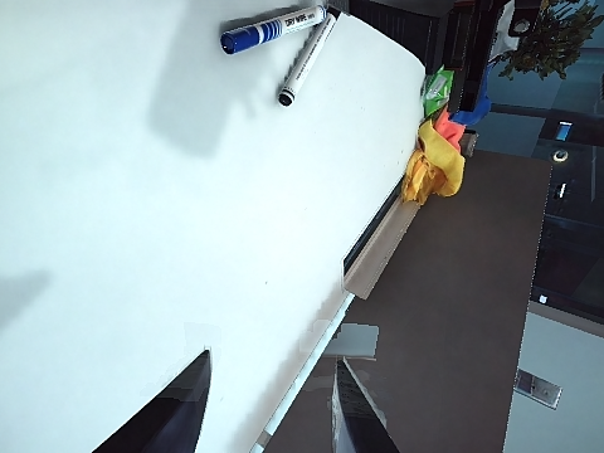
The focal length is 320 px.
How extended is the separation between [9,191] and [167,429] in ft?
0.55

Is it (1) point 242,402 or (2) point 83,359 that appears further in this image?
(1) point 242,402

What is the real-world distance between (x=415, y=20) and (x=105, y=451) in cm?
20.5

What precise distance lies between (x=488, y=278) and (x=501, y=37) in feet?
1.72

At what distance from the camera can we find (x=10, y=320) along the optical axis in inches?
7.22

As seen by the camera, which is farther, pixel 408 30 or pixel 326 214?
pixel 326 214

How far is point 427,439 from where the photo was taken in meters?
0.52

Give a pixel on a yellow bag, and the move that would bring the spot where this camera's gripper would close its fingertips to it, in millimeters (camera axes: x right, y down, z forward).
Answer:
(425,179), offset (347, -168, 780)

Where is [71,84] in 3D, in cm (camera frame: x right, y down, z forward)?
(-12.7, -7.8, 17.5)

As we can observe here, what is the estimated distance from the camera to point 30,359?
19.9 cm

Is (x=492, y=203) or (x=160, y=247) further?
(x=492, y=203)

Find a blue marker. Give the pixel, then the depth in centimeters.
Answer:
(308,14), 30.4 centimeters

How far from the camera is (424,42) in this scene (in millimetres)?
167

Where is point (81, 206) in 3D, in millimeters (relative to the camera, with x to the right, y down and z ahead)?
(-137, -12, 198)

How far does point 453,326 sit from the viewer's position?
65.5cm

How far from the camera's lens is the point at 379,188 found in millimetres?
702

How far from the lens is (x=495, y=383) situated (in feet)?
1.86

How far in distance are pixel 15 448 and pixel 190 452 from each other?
0.22 meters

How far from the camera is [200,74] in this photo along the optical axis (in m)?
0.24
